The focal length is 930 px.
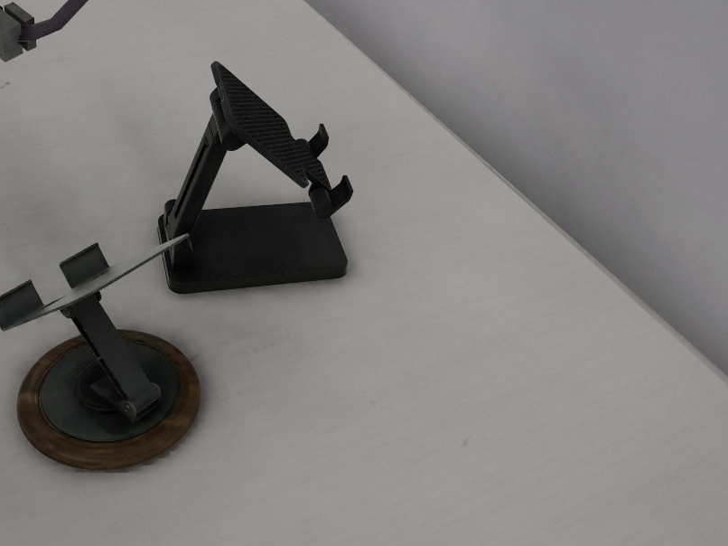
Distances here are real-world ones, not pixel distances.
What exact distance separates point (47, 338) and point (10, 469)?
0.09m

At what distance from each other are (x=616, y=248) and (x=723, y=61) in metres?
0.17

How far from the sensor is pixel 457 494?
0.50 m

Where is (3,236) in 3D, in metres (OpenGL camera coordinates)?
(-0.230, 0.023, -0.598)

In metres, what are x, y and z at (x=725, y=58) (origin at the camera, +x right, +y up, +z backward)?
(0.219, 0.130, -0.556)

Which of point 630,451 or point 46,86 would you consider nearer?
point 630,451

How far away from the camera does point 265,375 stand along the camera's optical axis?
0.54 meters

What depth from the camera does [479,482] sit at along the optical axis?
0.50 m

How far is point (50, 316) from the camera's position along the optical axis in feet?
1.81

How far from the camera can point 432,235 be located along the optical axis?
65.5 centimetres

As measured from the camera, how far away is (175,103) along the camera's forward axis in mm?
735

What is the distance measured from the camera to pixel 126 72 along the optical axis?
0.76 metres

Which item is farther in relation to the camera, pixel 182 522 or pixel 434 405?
pixel 434 405

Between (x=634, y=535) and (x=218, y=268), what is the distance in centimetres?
28.9

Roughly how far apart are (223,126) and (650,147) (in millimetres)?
291

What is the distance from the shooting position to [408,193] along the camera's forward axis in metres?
0.69

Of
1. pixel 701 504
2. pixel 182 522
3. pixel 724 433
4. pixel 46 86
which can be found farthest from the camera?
pixel 46 86
